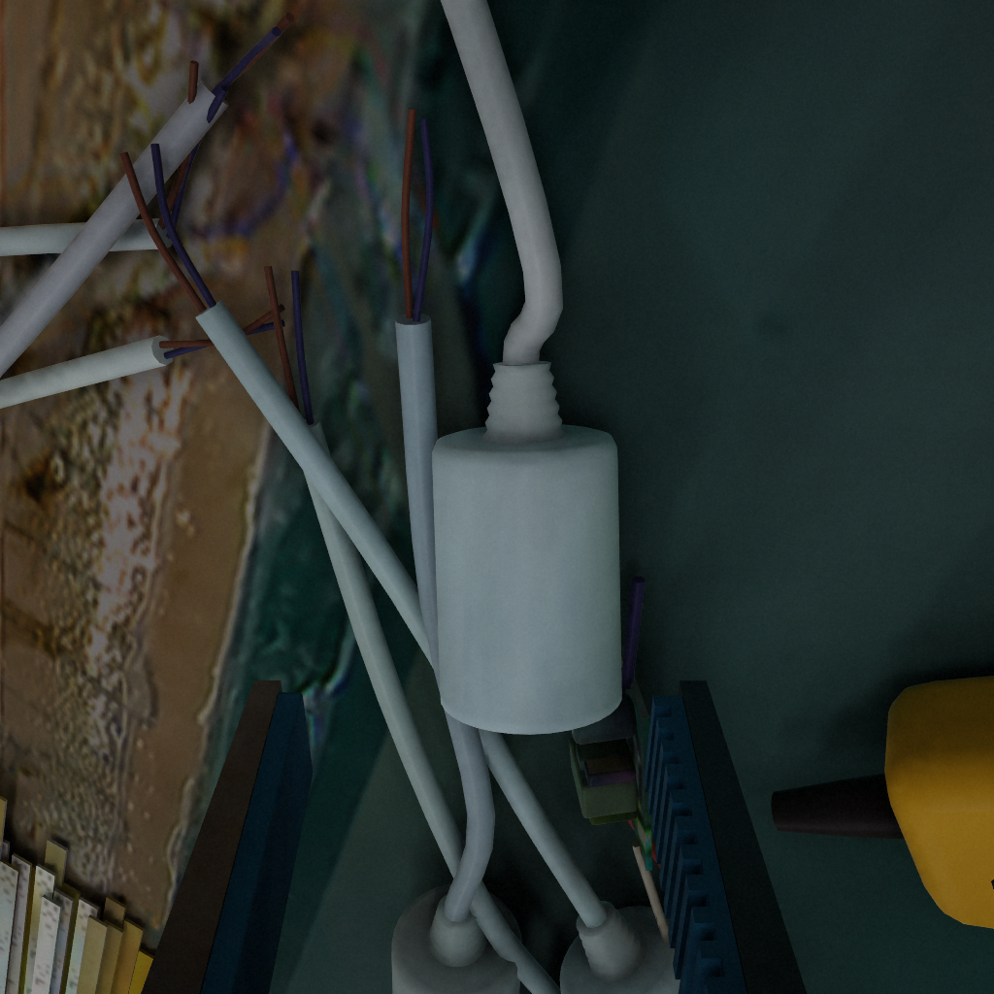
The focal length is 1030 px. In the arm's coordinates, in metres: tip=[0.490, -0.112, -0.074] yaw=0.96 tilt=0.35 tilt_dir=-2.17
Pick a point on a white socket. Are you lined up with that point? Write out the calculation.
White socket: pixel (499, 653)
Going straight down, the gripper lands at: (494, 705)
Offset right in the image ≈ 0.000 m
Offset up in the image ≈ 0.007 m
Image right, in the arm's axes = (cos(yaw), sin(yaw)) = (cos(0.96), sin(0.96)) = (0.574, 0.819)
Image up, in the arm's axes = (-sin(yaw), cos(yaw)) = (-0.819, 0.574)
Move = offset right × image right + offset up × image up = 0.000 × (0.574, 0.819) + 0.007 × (-0.819, 0.574) = (-0.006, 0.004) m
Target = tip + move = (0.490, -0.112) + (-0.006, 0.004) = (0.484, -0.108) m
Distance to move = √((-0.006)² + 0.004²) = 0.007 m
Lined up (within 0.02 m)? 0.007 < 0.02, so yes
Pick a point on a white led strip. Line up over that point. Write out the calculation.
White led strip: pixel (49, 913)
Going straight down, the gripper lands at: (494, 705)
Offset right in the image ≈ -0.149 m
Offset up in the image ≈ -0.160 m
Image right, in the arm's axes = (cos(yaw), sin(yaw)) = (cos(0.96), sin(0.96)) = (0.574, 0.819)
Image up, in the arm's axes = (-sin(yaw), cos(yaw)) = (-0.819, 0.574)
Move = offset right × image right + offset up × image up = -0.149 × (0.574, 0.819) + (-0.160) × (-0.819, 0.574) = (0.046, -0.214) m
Target = tip + move = (0.490, -0.112) + (0.046, -0.214) = (0.536, -0.326) m
Distance to move = √(0.046² + (-0.214)²) = 0.219 m
Lined up already (within 0.02 m)? 0.219 ≥ 0.02, so no
